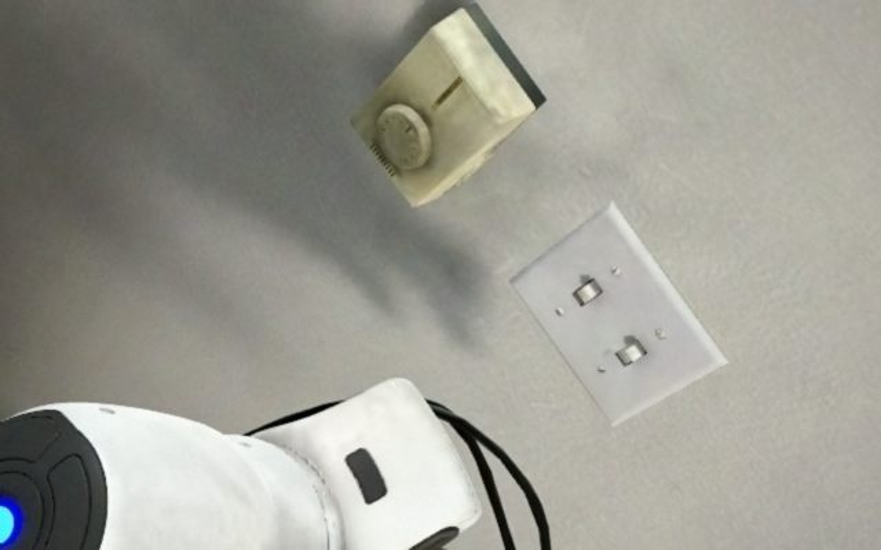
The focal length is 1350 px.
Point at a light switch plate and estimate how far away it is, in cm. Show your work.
Location: (638, 315)
Endpoints: (560, 241), (671, 394)
Size in pixels = sqrt((671 - 560)^2 + (394 - 241)^2) = 189 px
True size: about 11.4 cm
Distance from the camera = focal length * true size / size in pixels = 1350 * 11.4 / 189 = 81.4 cm
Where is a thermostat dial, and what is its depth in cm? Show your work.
Location: (408, 136)
Endpoints: (385, 110), (421, 164)
Size in pixels = sqrt((421 - 385)^2 + (164 - 110)^2) = 65 px
True size: about 3.9 cm
Distance from the camera = focal length * true size / size in pixels = 1350 * 3.9 / 65 = 81.0 cm
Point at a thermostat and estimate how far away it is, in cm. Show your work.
Location: (439, 81)
Endpoints: (407, 55), (485, 162)
Size in pixels = sqrt((485 - 407)^2 + (162 - 55)^2) = 132 px
True size: about 8.3 cm
Distance from the camera = focal length * true size / size in pixels = 1350 * 8.3 / 132 = 84.9 cm
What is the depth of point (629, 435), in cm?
86.3
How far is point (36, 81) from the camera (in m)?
1.176
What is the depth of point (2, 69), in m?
1.208
